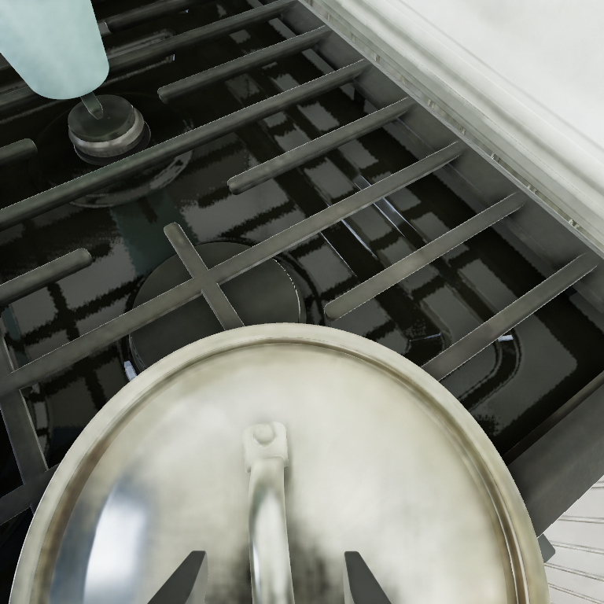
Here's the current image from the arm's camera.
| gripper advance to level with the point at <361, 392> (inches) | 2.8 |
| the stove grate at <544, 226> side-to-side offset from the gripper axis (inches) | 5.8 right |
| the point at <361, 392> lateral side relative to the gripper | right |
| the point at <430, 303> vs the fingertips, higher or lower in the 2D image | higher |
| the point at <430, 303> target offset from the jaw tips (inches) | 3.5 right; 1.7 up; 5.8 forward |
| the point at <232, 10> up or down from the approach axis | up |
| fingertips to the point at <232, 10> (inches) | 17.5 |
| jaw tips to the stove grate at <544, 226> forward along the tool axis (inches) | 5.4 |
